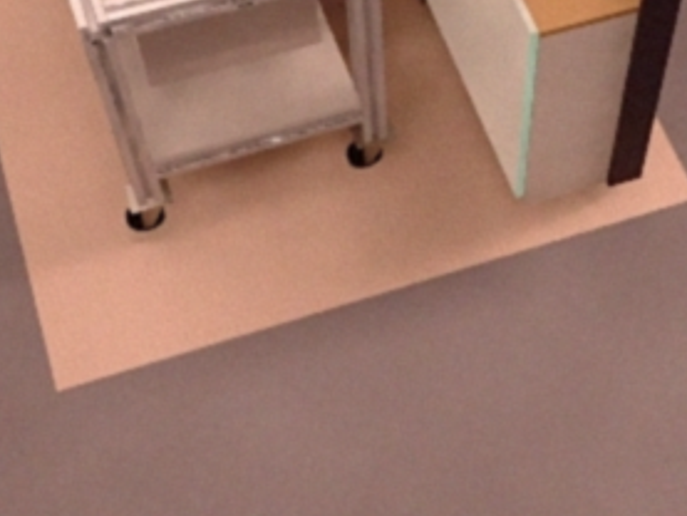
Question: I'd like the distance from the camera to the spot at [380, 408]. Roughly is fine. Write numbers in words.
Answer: seven feet

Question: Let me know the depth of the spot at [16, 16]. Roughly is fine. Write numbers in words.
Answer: eight feet

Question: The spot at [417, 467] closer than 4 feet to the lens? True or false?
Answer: false

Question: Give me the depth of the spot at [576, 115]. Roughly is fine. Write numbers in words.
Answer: seven feet

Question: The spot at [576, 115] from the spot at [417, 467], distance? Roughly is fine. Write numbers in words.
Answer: two feet

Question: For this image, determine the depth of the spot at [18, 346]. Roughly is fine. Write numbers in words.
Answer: seven feet

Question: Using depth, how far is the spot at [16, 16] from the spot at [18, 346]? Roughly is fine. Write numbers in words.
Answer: two feet

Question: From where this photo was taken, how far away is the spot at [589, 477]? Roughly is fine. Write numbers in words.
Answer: seven feet

